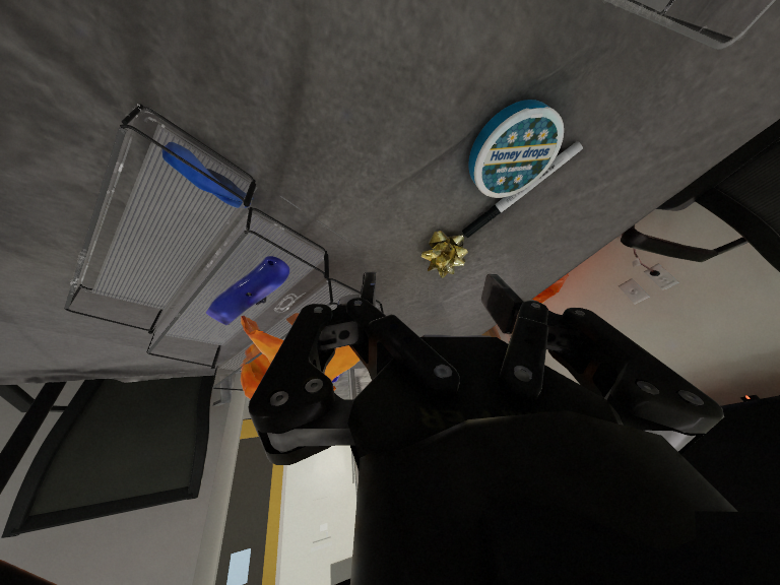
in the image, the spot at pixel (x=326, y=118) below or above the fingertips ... above
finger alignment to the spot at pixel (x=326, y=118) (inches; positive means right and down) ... [-3.0, -4.2]
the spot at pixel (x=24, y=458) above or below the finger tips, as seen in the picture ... below
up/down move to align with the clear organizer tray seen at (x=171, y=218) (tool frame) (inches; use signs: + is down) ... -1.2
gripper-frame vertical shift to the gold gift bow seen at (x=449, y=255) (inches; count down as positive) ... 1.2
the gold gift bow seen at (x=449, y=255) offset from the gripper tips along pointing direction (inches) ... 5.5
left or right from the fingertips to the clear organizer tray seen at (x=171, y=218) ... left
